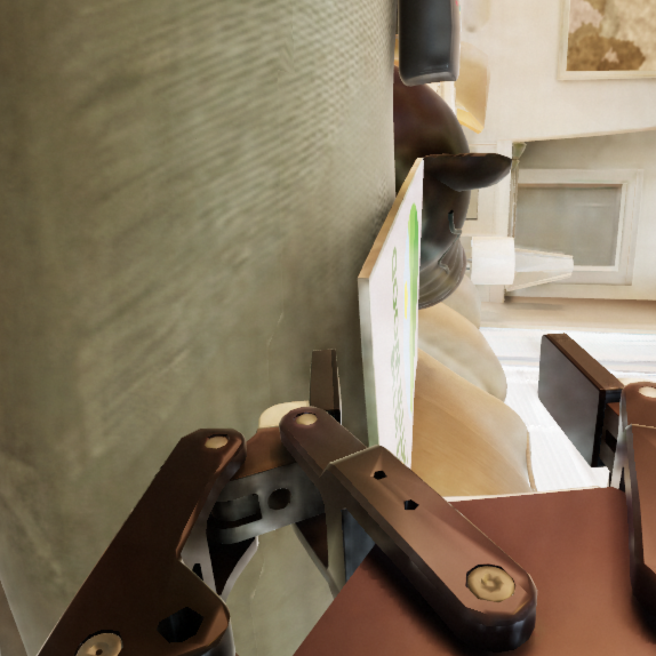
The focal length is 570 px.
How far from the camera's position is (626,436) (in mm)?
101

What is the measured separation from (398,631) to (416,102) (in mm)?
420

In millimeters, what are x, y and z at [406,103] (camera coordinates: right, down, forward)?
(59, -168, 428)

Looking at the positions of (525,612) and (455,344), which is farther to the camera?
(455,344)

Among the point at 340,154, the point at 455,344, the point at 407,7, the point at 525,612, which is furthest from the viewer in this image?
the point at 455,344

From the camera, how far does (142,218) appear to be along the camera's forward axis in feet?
0.629

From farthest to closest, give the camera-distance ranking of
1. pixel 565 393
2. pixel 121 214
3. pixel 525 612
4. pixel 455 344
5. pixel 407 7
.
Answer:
pixel 455 344 → pixel 407 7 → pixel 121 214 → pixel 565 393 → pixel 525 612

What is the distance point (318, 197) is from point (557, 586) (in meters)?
0.168

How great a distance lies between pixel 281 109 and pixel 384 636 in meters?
0.173

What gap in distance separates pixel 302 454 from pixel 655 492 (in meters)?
0.060

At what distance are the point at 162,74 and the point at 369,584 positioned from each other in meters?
0.166

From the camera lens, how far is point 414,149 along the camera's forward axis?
41.8 centimetres

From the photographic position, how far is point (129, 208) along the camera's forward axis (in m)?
0.190

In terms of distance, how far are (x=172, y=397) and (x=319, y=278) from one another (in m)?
0.071

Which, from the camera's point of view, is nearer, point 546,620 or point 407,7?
point 546,620

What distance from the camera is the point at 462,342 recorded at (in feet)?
3.599

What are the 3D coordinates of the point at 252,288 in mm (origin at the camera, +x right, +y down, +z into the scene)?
(-27, -14, 209)

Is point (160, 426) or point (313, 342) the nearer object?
point (160, 426)

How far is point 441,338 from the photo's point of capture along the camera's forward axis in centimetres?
108.3

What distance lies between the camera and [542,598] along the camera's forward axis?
7.6cm

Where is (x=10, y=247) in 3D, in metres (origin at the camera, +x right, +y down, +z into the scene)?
(-0.102, -0.026, 0.190)

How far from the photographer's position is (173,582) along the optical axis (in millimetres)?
82

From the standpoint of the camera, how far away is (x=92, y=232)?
0.190 m
